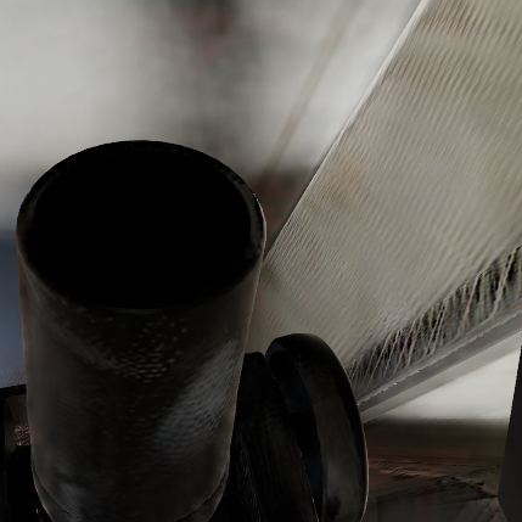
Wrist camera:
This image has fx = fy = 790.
Prompt: Give the distance from the end effector fingertips to the surface at 184,177.
Response: 0.039 m.

Prompt: Give the distance from the end effector fingertips to the surface at 185,259.
Response: 0.038 m.

